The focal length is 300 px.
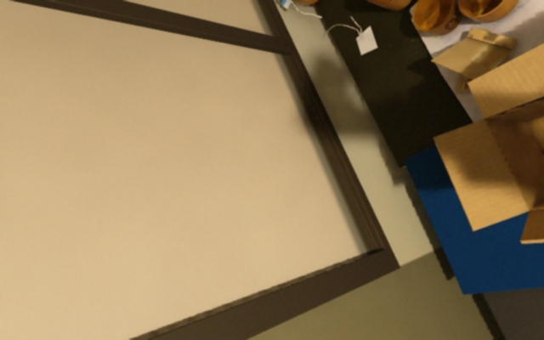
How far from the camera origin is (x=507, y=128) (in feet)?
1.519

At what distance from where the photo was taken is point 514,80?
40.5 cm

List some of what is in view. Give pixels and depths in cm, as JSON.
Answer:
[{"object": "white card", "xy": [366, 44], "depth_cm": 82.6}]

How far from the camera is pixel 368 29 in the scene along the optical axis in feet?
2.685

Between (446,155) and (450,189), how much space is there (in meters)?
0.249

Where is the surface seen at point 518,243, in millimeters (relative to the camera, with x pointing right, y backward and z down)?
(443, -546, 132)

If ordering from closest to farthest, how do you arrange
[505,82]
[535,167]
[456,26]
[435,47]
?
[505,82]
[535,167]
[456,26]
[435,47]

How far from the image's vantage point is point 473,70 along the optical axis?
0.534m

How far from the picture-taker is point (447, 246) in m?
0.644

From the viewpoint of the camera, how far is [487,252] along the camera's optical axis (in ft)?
1.921

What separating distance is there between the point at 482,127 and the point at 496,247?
280 mm

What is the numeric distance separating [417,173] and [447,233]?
0.140 m

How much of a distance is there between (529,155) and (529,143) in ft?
0.112

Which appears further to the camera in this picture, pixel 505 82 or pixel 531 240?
pixel 505 82

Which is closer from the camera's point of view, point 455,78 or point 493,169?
point 493,169

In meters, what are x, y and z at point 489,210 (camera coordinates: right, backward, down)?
(0.290, -0.405, 0.054)

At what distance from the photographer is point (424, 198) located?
2.225ft

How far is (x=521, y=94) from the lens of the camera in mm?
398
